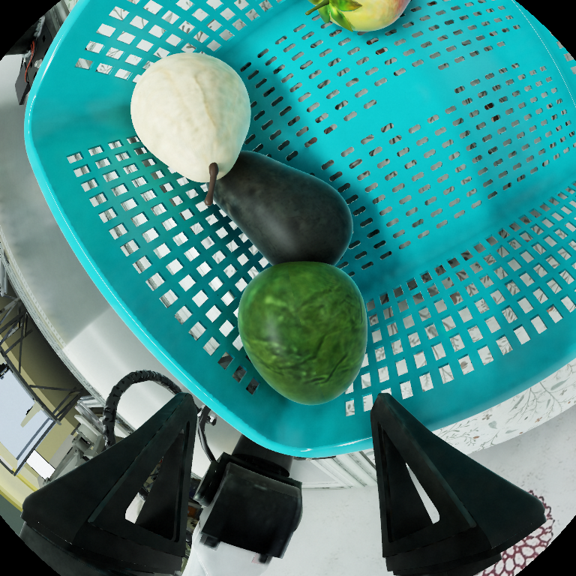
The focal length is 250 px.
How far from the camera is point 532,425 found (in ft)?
0.71

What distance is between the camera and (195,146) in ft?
0.28

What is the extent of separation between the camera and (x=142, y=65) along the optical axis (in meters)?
0.09

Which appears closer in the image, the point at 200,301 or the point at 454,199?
the point at 454,199

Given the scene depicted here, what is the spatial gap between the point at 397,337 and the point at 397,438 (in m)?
0.07

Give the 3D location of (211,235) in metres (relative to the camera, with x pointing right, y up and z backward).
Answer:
(-0.045, 0.031, -0.142)

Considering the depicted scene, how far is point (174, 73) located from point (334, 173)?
0.11 metres

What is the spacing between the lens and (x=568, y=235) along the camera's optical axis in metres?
0.08

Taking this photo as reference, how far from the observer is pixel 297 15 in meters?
0.09

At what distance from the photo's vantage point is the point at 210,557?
102mm

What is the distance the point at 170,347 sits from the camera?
0.10 meters

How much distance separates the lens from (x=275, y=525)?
0.13 metres

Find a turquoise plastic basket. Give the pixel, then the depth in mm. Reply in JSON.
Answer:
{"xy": [78, 113], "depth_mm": 83}

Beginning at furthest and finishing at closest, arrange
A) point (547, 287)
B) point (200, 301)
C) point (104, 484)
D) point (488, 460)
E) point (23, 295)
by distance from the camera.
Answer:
point (23, 295) → point (488, 460) → point (200, 301) → point (547, 287) → point (104, 484)

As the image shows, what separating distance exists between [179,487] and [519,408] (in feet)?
1.25

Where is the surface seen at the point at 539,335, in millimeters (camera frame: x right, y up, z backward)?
(112, -21, -71)

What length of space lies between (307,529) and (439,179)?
23.48 inches

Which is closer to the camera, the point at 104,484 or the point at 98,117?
the point at 104,484

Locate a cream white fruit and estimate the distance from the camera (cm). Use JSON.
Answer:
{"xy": [190, 95], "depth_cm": 8.1}

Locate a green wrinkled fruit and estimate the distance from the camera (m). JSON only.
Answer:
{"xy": [289, 328], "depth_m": 0.092}
